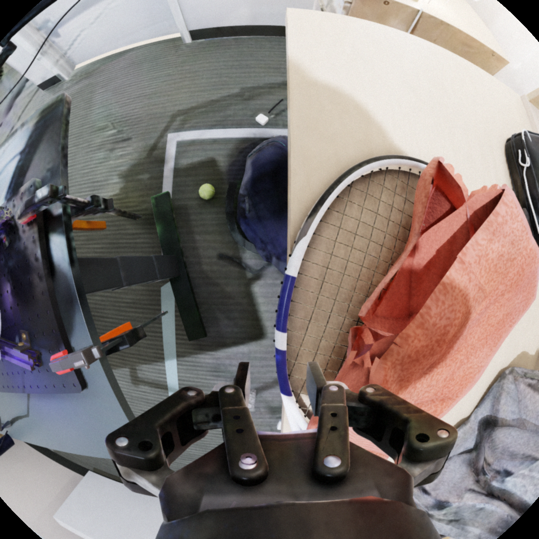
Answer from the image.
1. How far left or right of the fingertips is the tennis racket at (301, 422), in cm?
right: 2.7 cm
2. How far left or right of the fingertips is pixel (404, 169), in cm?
right: 14.5 cm
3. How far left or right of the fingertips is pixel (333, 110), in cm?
right: 6.7 cm
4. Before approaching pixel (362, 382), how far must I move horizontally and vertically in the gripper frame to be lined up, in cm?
right: 6.7 cm; down: 1.7 cm
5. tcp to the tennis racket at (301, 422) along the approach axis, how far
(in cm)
5.7 cm
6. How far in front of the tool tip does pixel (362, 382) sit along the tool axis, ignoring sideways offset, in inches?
0.3 in
